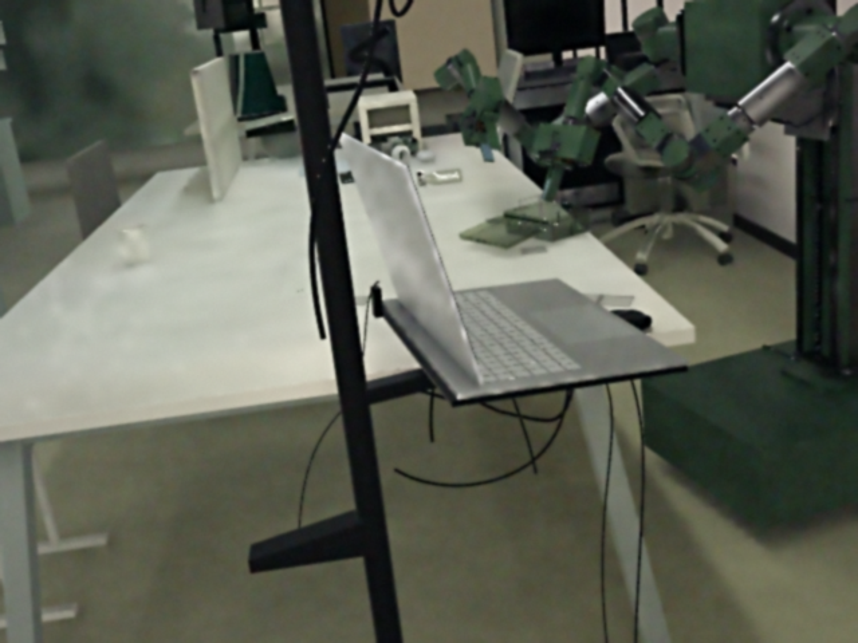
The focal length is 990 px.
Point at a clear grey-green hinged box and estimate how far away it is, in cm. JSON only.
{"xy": [578, 220], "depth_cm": 204.8}
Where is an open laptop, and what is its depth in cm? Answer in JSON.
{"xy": [492, 328], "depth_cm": 122.7}
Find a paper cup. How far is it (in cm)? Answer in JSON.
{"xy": [132, 239], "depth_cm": 227.1}
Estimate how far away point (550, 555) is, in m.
2.302
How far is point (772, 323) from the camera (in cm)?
357.0
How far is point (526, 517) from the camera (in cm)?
247.6
